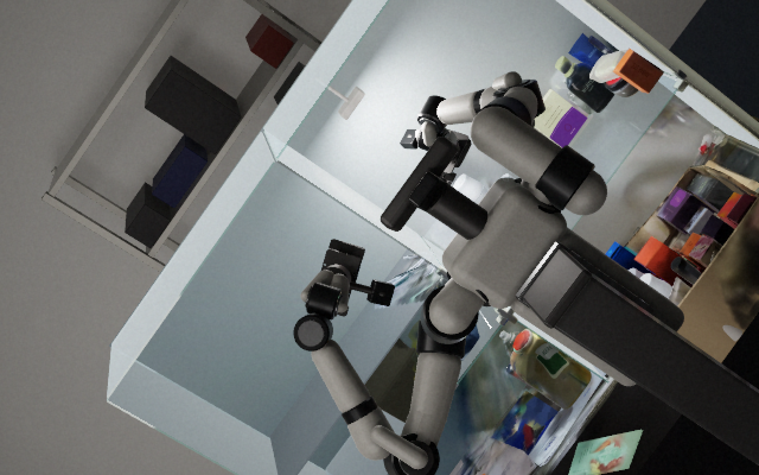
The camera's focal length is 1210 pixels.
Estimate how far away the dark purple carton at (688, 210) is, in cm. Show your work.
Real size ≈ 7.6 cm
Edges: (676, 228), (698, 198)
Size in the image = √((698 − 676)² + (228 − 198)²) = 37 px
Distance from the camera = focal length × real size / size in the image = 1210 × 7.6 / 37 = 248.5 cm
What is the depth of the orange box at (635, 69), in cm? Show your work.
Real size ≈ 9.4 cm
Edges: (620, 59), (655, 83)
Size in the image = √((655 − 620)² + (83 − 59)²) = 42 px
Distance from the camera = focal length × real size / size in the image = 1210 × 9.4 / 42 = 270.8 cm
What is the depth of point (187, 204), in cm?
444.6
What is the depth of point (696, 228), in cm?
247.0
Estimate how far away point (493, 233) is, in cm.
201.6
